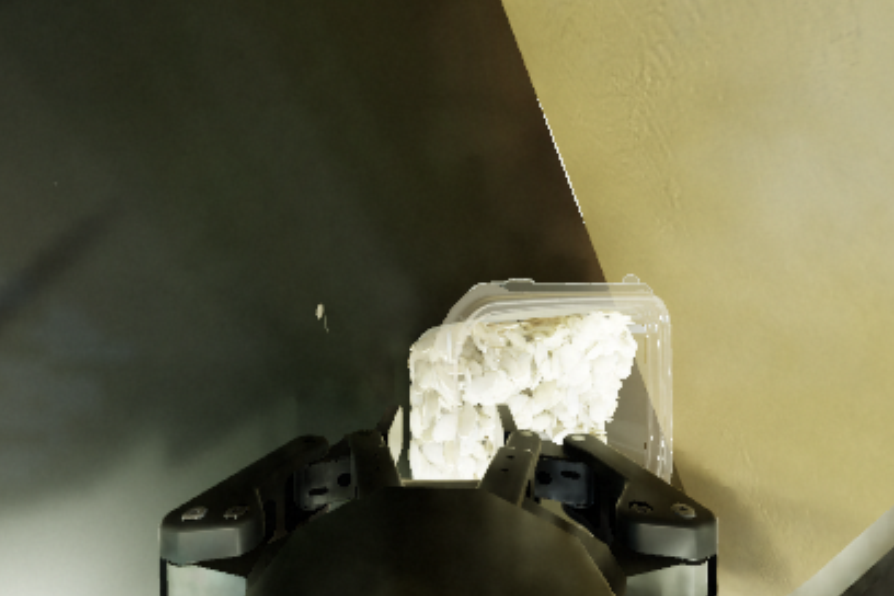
**Question:** Check whether the spot at [835, 198] lies right of the TCP. Return a boolean.
**Answer:** true

**Question:** What distance is the spot at [474, 23] from the robot's fingertips? (in cm) Roughly is fine.
**Answer:** 23 centimetres

**Question:** What is the depth gap between the gripper fingertips and the spot at [835, 198], along the approach direction only? (in cm) Roughly is fine.
**Answer:** 1 centimetre

